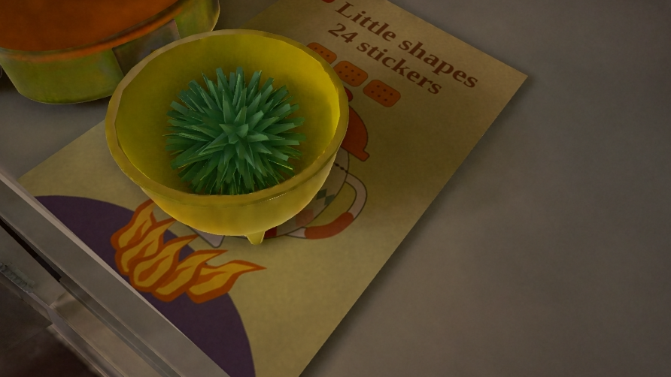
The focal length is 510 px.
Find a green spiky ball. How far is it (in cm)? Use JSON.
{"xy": [239, 137], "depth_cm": 13.5}
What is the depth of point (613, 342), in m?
0.142
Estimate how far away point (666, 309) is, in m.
0.149
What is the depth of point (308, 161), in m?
0.159
